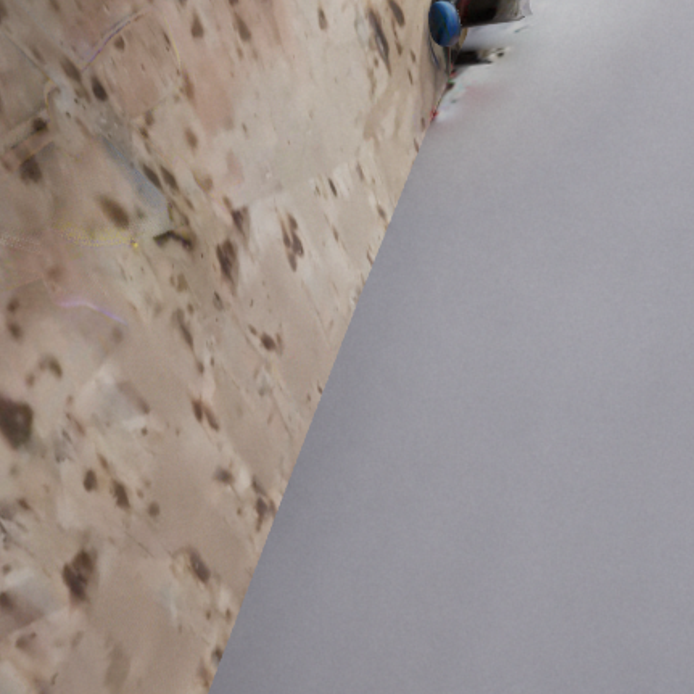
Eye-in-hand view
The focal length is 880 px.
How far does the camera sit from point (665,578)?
About 38.3 centimeters.
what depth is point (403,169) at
Roughly 61.3 centimeters from the viewpoint.
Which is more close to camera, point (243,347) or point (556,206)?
Point (243,347) is closer to the camera.
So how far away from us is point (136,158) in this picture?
It's about 35.2 centimeters away.
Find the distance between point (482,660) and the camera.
38.5 centimeters, roughly.
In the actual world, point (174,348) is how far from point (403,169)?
It comes to 28.7 centimeters.
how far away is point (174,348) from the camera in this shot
Roughly 38.0 centimeters from the viewpoint.
